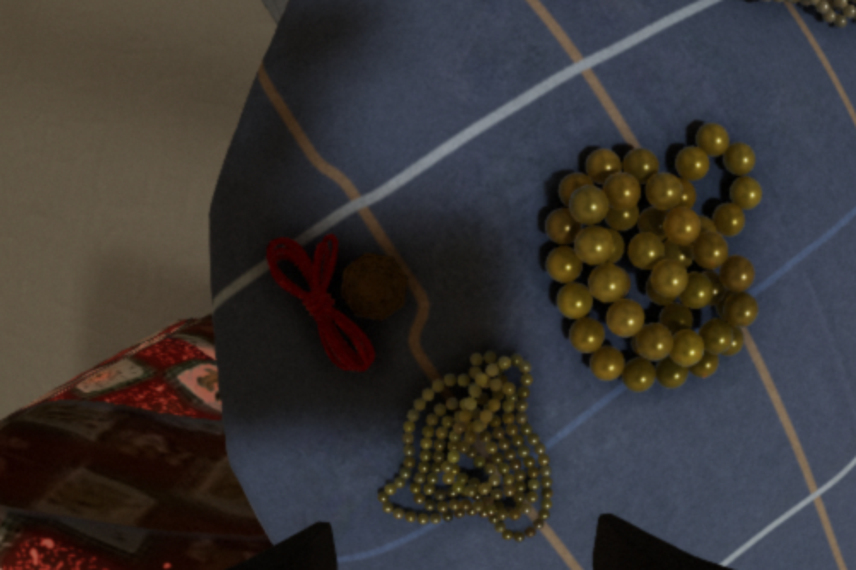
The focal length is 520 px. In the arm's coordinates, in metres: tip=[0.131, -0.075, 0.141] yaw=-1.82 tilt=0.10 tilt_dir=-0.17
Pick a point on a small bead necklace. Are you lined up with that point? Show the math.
Small bead necklace: at (523, 451)
Where the gripper would land: (466, 449)
Gap right in the image ≈ 0.018 m
Gap up in the image ≈ -0.004 m
Image right, in the arm's axes = (cos(yaw), sin(yaw)) = (cos(-1.82), sin(-1.82)) = (-0.247, -0.969)
Image up, in the arm's axes = (-sin(yaw), cos(yaw)) = (0.969, -0.247)
Move = gap right × image right + gap up × image up = 0.018 × (-0.247, -0.969) + (-0.004) × (0.969, -0.247) = (-0.008, -0.016) m
New position = tip + move = (0.131, -0.075) + (-0.008, -0.016) = (0.123, -0.091) m
Distance to move = √((-0.008)² + (-0.016)²) = 0.018 m
Lined up (within 0.02 m)? 0.018 < 0.02, so yes
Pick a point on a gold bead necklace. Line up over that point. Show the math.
Gold bead necklace: at (655, 337)
Where the gripper would land: (466, 449)
Gap right in the image ≈ 0.054 m
Gap up in the image ≈ 0.039 m
Image right, in the arm's axes = (cos(yaw), sin(yaw)) = (cos(-1.82), sin(-1.82)) = (-0.247, -0.969)
Image up, in the arm's axes = (-sin(yaw), cos(yaw)) = (0.969, -0.247)
Move = gap right × image right + gap up × image up = 0.054 × (-0.247, -0.969) + 0.039 × (0.969, -0.247) = (0.024, -0.062) m
New position = tip + move = (0.131, -0.075) + (0.024, -0.062) = (0.155, -0.137) m
Distance to move = √(0.024² + (-0.062)²) = 0.066 m
Already lined up (within 0.02 m)? 0.066 ≥ 0.02, so no
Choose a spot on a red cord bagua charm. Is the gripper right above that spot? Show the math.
Red cord bagua charm: at (323, 304)
Where the gripper would land: (466, 449)
Gap right in the image ≈ -0.044 m
Gap up in the image ≈ 0.046 m
Image right, in the arm's axes = (cos(yaw), sin(yaw)) = (cos(-1.82), sin(-1.82)) = (-0.247, -0.969)
Image up, in the arm's axes = (-sin(yaw), cos(yaw)) = (0.969, -0.247)
Move = gap right × image right + gap up × image up = -0.044 × (-0.247, -0.969) + 0.046 × (0.969, -0.247) = (0.055, 0.031) m
New position = tip + move = (0.131, -0.075) + (0.055, 0.031) = (0.186, -0.044) m
Distance to move = √(0.055² + 0.031²) = 0.063 m
Lined up (within 0.02 m)? 0.063 ≥ 0.02, so no
